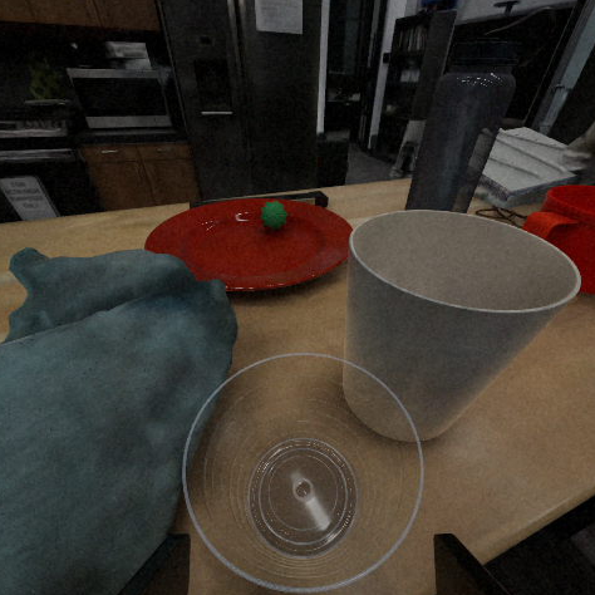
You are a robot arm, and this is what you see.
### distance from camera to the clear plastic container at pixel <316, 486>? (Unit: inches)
6

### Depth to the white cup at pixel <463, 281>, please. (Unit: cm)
18

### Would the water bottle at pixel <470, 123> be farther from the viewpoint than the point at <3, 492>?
yes

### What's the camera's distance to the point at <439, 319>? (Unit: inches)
4

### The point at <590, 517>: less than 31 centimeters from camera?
no

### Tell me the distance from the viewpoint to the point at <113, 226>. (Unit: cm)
46

